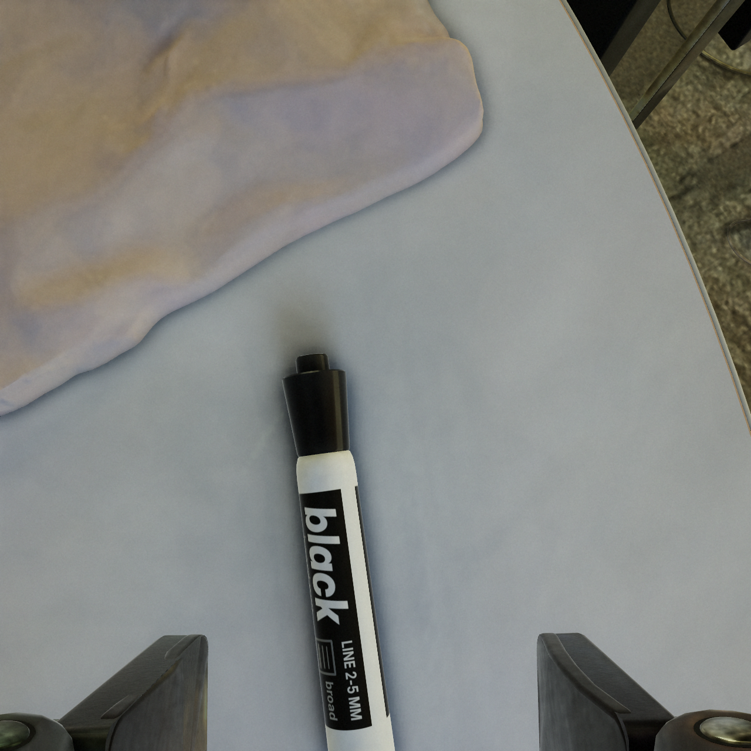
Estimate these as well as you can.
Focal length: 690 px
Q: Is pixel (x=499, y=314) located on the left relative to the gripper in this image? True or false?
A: false
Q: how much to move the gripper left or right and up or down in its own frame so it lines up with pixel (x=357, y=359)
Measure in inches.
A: left by 0.2 in and up by 2.6 in
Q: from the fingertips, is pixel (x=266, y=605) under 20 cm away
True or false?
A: true
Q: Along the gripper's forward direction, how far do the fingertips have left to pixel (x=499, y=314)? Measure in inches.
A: 4.2 in
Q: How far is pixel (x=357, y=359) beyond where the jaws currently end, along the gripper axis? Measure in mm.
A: 106 mm
